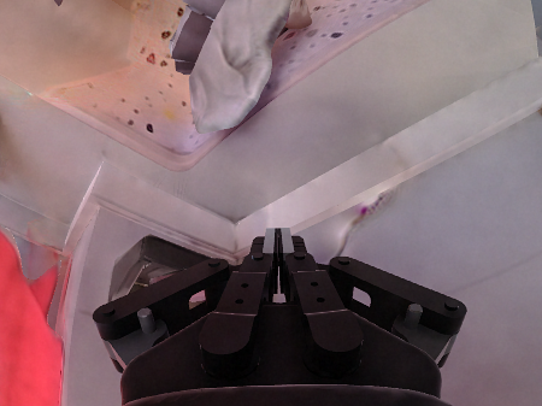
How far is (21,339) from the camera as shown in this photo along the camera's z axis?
16.2 centimetres

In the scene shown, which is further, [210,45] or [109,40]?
[109,40]

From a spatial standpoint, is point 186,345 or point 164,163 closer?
point 186,345

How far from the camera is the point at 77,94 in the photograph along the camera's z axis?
202mm

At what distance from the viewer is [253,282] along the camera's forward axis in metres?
0.085

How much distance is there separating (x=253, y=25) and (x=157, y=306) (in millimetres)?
187

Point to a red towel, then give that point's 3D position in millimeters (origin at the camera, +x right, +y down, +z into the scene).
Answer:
(15, 318), at (-260, 114, 170)

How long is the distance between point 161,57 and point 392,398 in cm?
35.1

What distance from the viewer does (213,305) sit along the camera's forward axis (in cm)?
10.7

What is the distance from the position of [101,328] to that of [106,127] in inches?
8.48

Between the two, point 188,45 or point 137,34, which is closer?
point 188,45

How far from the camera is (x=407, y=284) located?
0.285ft

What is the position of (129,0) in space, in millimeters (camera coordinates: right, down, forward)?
(-153, -220, 210)

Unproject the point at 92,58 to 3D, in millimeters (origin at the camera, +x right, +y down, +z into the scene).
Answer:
(-194, -159, 223)

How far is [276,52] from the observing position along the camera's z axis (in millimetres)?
235

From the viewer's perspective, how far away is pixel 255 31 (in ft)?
0.565

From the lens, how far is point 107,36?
236 millimetres

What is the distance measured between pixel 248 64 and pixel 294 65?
43mm
